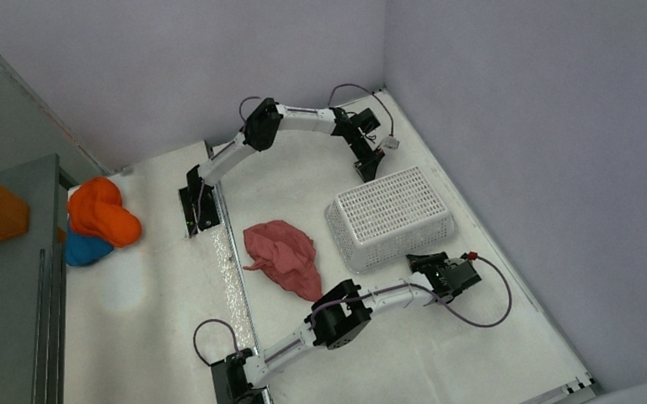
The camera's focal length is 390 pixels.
Q: The orange clothing at column 93, row 215 is less than 20 inches from camera, true?
A. No B. Yes
A: A.
Q: The blue clothing at column 83, row 247 is less than 30 inches from camera, true?
A. Yes B. No
A: B.
Q: The white plastic basket at column 354, row 267 is less than 60 inches from camera, true?
A. No B. Yes
A: B.
Q: Pixel column 12, row 172 is less than 30 inches from camera, true?
A. Yes B. No
A: B.
